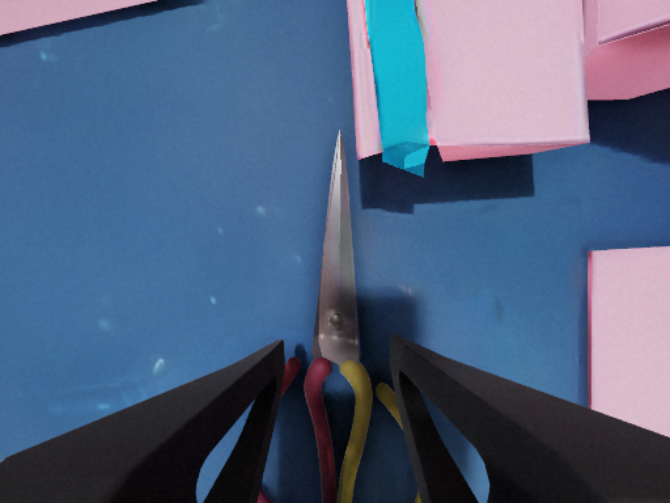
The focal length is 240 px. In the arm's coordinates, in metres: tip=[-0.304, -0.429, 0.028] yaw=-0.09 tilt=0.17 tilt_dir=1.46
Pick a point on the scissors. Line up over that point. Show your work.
Scissors: at (344, 338)
Going straight down, the gripper lands at: (336, 335)
Error right in the picture: about 0.004 m
Error up in the picture: about -0.002 m
Picture right, in the arm's axes = (cos(yaw), sin(yaw)) = (cos(-0.09), sin(-0.09)) = (0.996, -0.090)
Picture up, in the arm's axes = (-sin(yaw), cos(yaw)) = (0.090, 0.996)
Move = error right * picture right + error up * picture up = 0.004 * (0.996, -0.090) + (-0.002) * (0.090, 0.996) = (0.004, -0.002) m
Goal = tip + move = (-0.304, -0.429) + (0.004, -0.002) = (-0.300, -0.431) m
Length of the move = sqrt(0.004^2 + (-0.002)^2) = 0.004 m
Lined up to begin with (within 0.02 m)? 0.004 < 0.02, so yes
